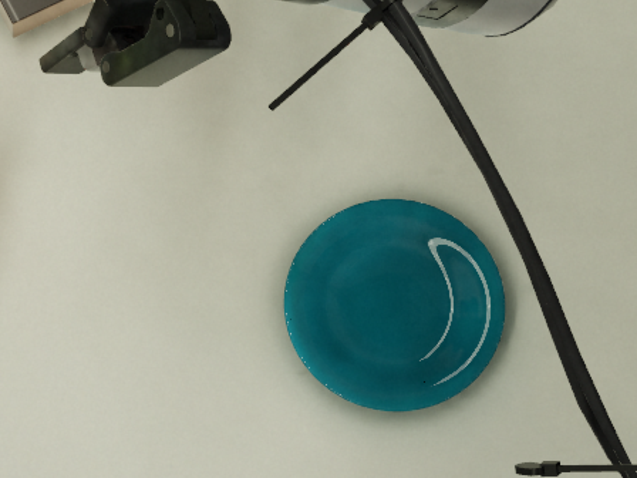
* **the teal plate at (424, 335) grasp width (m):** 0.1
